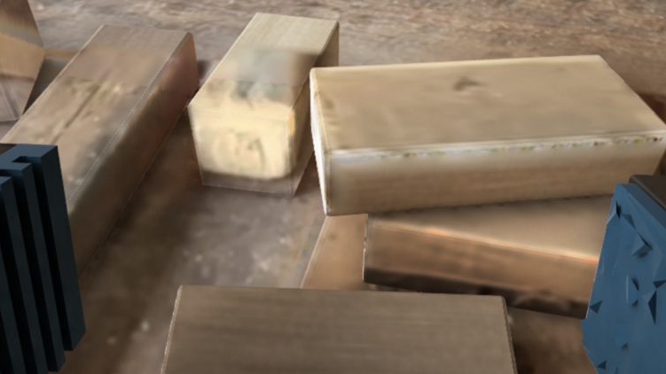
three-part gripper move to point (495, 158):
right 2.3 cm / up 0.5 cm / forward 2.1 cm
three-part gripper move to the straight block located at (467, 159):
right 1.8 cm / up 0.5 cm / forward 2.0 cm
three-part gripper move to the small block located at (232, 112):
left 2.3 cm / up 0.2 cm / forward 6.1 cm
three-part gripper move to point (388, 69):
right 0.8 cm / up 1.5 cm / forward 3.6 cm
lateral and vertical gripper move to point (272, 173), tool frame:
left 1.7 cm / down 1.3 cm
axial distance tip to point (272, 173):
6.6 cm
